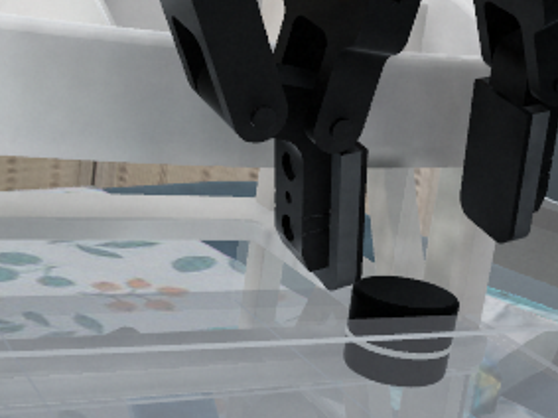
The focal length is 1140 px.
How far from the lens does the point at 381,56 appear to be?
0.760ft

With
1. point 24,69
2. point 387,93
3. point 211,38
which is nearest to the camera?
point 211,38

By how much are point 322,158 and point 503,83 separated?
54mm

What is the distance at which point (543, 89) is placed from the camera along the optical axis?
25.8 centimetres

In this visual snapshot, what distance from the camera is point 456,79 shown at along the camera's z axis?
30.3 centimetres

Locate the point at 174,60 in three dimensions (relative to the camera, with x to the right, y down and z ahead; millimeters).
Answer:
(-24, -34, 264)

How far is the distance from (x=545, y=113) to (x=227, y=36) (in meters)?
0.087

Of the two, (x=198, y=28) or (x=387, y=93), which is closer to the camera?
(x=198, y=28)

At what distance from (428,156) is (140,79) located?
8.5cm

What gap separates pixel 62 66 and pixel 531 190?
114 mm

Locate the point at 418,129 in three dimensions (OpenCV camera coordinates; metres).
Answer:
(0.037, -0.021, 0.300)

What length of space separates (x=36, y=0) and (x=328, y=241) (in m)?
0.124

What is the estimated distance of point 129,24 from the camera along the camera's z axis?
0.316m

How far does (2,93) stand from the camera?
0.816 feet

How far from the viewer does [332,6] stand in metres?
0.230

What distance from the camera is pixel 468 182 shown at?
0.289 metres

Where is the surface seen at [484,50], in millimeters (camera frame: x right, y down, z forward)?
(50, -39, 274)

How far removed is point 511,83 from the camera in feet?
0.874

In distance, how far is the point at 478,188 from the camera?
0.938 ft

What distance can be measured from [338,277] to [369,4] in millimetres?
68

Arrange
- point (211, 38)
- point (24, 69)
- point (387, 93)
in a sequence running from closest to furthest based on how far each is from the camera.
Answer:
point (211, 38) → point (24, 69) → point (387, 93)

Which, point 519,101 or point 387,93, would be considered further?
point 387,93
